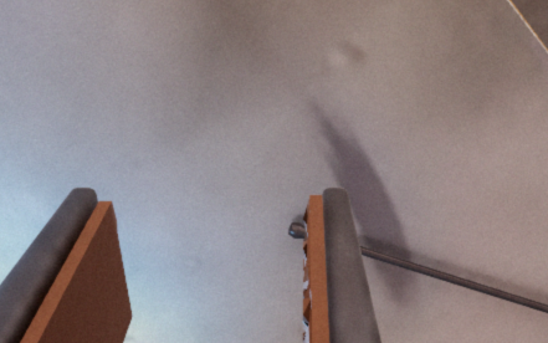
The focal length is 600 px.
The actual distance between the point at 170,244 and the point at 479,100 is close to 78 millimetres.
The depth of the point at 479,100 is 123 millimetres.
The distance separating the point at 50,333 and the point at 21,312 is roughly 4 millimetres.
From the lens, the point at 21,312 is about 73 millimetres away.
